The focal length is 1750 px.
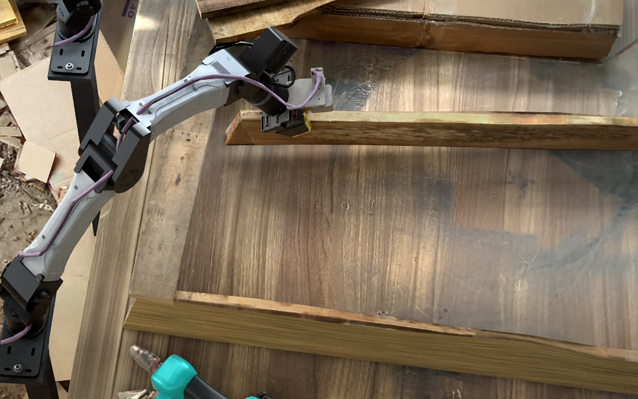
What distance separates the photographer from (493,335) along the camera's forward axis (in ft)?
9.41

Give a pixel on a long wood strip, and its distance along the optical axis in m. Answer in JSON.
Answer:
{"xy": [521, 136], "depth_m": 3.129}

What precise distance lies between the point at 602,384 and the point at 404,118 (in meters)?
0.58

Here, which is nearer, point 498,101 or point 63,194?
point 498,101

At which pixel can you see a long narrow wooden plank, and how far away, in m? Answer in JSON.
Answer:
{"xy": [437, 343], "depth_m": 2.891}

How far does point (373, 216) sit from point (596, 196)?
1.325 ft

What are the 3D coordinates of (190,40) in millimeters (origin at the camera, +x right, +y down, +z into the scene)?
(-238, -295, 3260)

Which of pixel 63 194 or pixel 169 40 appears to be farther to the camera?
pixel 63 194

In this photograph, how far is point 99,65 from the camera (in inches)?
153.91

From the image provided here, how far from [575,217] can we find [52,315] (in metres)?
0.93

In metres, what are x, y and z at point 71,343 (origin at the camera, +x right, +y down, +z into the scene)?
(-0.530, 0.307, 3.753)

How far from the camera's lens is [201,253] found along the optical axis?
120.30 inches

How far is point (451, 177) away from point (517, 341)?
0.41 metres

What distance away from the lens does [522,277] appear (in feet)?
10.01

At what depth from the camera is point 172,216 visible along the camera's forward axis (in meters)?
2.99

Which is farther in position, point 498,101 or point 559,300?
point 498,101

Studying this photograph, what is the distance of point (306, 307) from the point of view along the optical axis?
288.7 centimetres

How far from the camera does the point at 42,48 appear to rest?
415.7 cm

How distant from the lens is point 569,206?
10.265 ft
